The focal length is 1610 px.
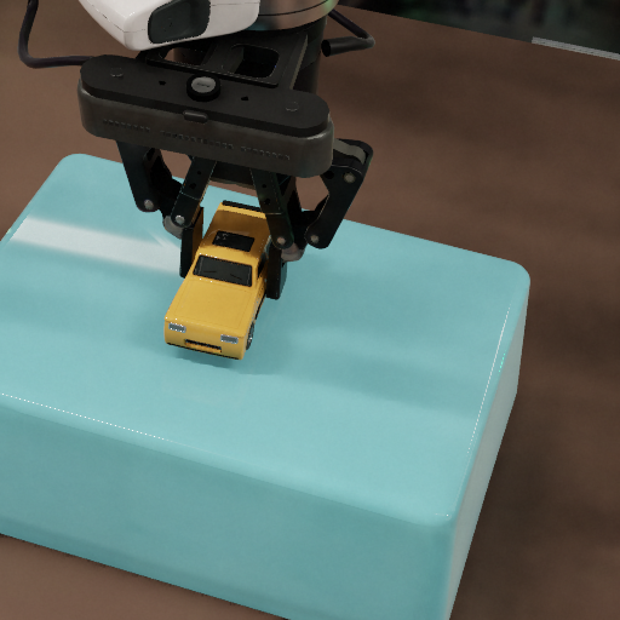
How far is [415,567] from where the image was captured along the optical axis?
2.744ft

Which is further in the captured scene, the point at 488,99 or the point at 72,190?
the point at 488,99

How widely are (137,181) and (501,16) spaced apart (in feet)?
3.83

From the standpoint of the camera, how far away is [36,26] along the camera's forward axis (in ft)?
4.36

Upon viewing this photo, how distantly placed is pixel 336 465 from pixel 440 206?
39.4cm

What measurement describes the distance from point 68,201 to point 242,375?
184 millimetres

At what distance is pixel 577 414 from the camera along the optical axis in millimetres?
1031

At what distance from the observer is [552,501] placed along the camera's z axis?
0.97m

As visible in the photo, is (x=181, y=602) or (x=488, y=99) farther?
(x=488, y=99)

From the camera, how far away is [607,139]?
1.27 m

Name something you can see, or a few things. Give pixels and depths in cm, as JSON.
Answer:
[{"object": "yellow toy car", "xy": [211, 308], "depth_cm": 87.5}]

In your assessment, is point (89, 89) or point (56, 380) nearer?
point (89, 89)

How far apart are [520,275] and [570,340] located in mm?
133

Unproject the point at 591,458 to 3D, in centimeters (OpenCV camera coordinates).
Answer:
(17.5, 9.2, 100.3)

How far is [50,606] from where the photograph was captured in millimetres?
880

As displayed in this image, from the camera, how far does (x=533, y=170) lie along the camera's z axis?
4.047 feet

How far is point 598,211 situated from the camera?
1201mm

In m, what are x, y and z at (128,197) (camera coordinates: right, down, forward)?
(-0.112, -0.069, 0.994)
